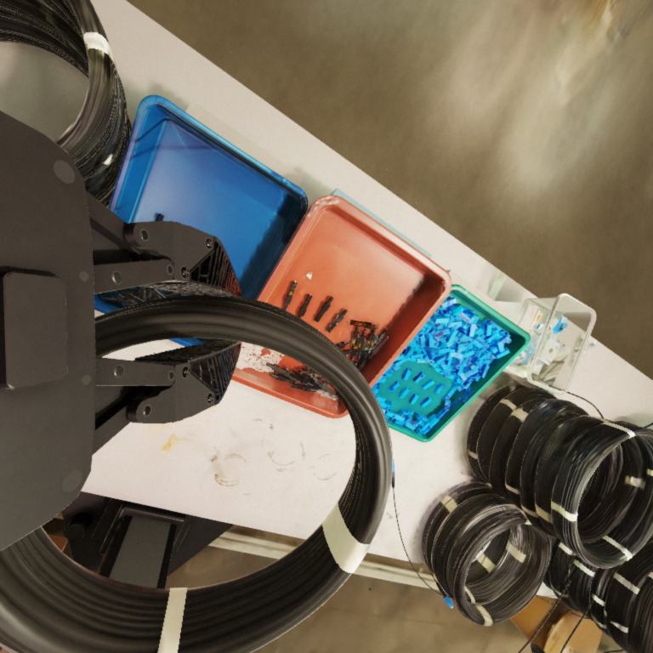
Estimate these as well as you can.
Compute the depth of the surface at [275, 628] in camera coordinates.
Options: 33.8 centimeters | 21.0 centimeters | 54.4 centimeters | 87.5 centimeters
21.0 centimeters
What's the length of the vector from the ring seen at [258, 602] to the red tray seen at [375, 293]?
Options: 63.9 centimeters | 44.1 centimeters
44.1 centimeters
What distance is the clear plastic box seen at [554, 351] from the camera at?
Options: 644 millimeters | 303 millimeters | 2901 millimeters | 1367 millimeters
644 millimeters
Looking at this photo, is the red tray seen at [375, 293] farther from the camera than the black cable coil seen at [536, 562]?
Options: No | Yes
No
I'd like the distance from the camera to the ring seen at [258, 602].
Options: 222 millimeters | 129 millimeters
222 millimeters
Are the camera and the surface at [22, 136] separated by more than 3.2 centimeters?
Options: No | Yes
Yes
